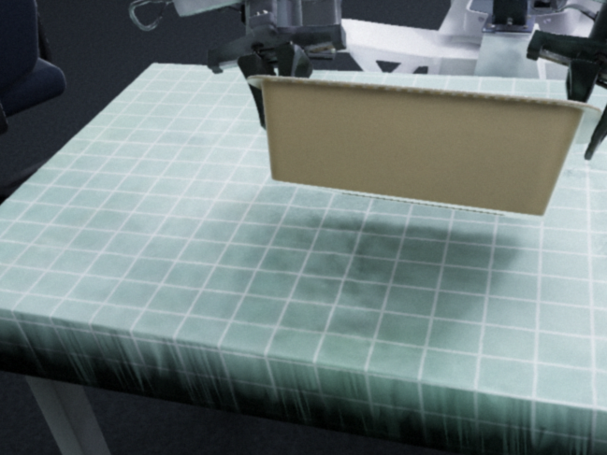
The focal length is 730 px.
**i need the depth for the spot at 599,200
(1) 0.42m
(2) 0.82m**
(2)

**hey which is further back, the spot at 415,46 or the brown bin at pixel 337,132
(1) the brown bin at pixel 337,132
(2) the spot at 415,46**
(2)

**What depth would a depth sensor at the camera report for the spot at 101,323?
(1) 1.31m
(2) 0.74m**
(2)

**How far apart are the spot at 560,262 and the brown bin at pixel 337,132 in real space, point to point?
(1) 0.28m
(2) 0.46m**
(1)

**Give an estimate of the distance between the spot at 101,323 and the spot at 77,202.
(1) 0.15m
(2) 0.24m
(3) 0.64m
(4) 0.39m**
(2)

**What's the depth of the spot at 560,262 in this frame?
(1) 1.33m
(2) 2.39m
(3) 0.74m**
(3)

